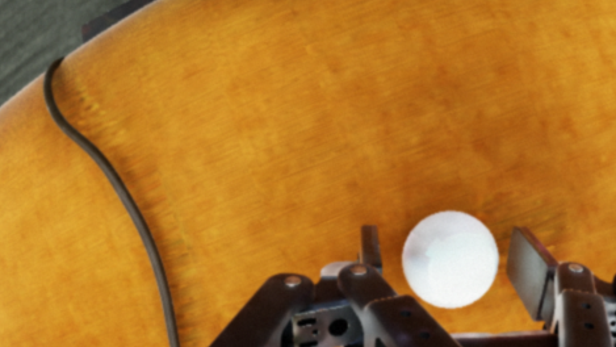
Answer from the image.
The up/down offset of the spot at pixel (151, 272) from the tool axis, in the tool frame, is 2.1 cm down.
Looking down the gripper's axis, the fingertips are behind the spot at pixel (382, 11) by 4.6 cm.
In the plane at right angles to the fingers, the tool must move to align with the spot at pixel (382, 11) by 2.4 cm left and 9.4 cm up.
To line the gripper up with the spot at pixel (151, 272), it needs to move 13.3 cm left.
